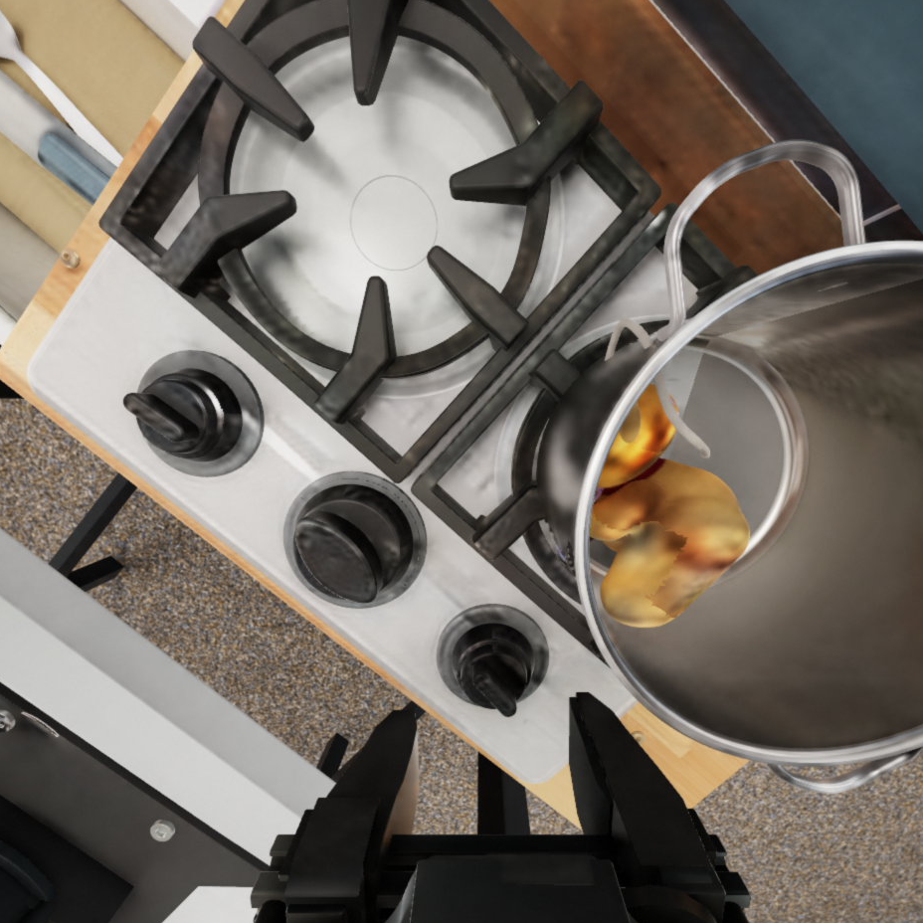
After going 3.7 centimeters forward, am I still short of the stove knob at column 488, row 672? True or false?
false
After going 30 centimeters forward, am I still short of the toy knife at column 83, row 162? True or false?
false
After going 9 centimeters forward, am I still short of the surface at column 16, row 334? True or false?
false
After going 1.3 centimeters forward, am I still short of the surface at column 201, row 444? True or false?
true
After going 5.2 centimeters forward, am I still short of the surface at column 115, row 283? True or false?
false
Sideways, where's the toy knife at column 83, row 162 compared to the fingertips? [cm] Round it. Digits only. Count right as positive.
-24
